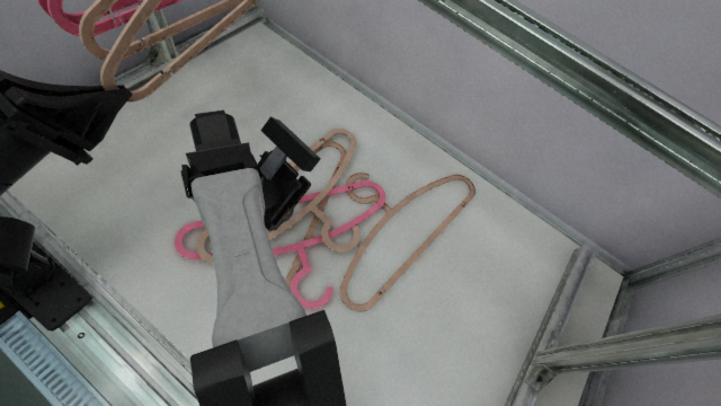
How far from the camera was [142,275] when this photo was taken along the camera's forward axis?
2.033 ft

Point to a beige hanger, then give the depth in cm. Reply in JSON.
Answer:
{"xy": [336, 178], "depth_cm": 77.3}

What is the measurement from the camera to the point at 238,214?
12.40 inches

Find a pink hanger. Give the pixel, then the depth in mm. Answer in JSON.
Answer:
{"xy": [321, 301], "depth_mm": 644}

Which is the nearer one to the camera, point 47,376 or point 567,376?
point 47,376

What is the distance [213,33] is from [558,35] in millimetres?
428

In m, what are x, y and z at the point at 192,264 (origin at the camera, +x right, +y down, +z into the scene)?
(-0.307, 0.112, 0.644)

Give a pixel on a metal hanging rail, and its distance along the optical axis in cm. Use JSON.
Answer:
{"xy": [573, 59], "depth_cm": 27.7}

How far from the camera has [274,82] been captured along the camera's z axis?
89.7 centimetres

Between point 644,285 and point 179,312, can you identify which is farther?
point 644,285

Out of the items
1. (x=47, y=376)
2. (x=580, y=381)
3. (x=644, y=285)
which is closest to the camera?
(x=47, y=376)

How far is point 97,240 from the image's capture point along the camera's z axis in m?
0.635

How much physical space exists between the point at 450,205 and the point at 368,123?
28.7 cm

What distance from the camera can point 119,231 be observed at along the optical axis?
64.9 cm

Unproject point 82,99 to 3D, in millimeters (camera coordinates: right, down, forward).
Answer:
(-308, -114, 393)

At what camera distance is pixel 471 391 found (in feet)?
2.051

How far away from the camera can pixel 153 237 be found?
0.655 meters

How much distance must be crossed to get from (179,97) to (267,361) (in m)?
0.746

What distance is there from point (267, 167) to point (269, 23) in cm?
69.9

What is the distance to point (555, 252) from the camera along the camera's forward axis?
802 mm
